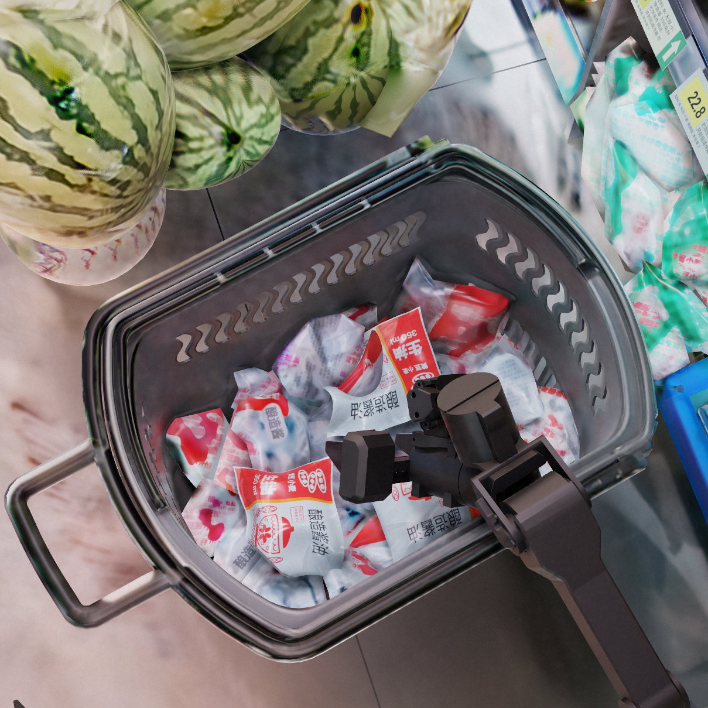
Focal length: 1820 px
(1) At what distance from the camera does the black plastic basket located at (435, 194) appear? Round it.
Solution: approx. 1.8 meters
(2) Which is more close to camera, the watermelon located at (335, 97) or pixel (619, 662)?
Solution: pixel (619, 662)
(3) How far are pixel (65, 12) and pixel (159, 543) from each other? Round it.
Solution: approx. 0.5 meters
(4) Let me know the depth of pixel (321, 483). Round it.
Solution: approx. 1.8 meters
(5) Pixel (65, 12) — depth? Round it.
Solution: approx. 1.7 meters
(6) Is it more than 5 meters from the camera to pixel (441, 338)? (yes/no)
Solution: no
